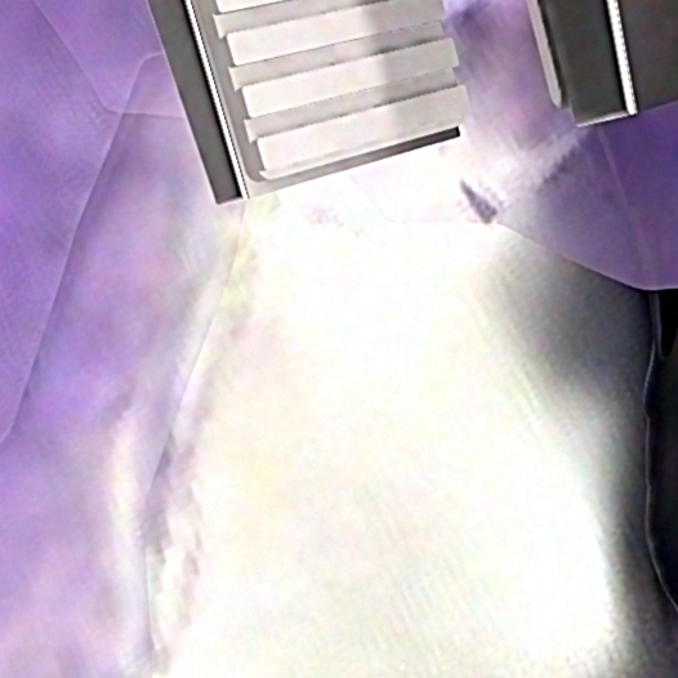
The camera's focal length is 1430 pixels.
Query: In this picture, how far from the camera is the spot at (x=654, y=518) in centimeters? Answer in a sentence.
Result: The camera's distance to the spot at (x=654, y=518) comes out to 38.1 centimeters.
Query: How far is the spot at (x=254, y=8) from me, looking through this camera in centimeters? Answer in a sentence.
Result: The camera is separated from the spot at (x=254, y=8) by 11.4 centimeters.
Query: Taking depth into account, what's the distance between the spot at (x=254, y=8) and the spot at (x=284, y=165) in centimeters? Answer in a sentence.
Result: The distance of the spot at (x=254, y=8) from the spot at (x=284, y=165) is about 1.2 centimeters.
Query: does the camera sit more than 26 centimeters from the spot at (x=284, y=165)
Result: No.
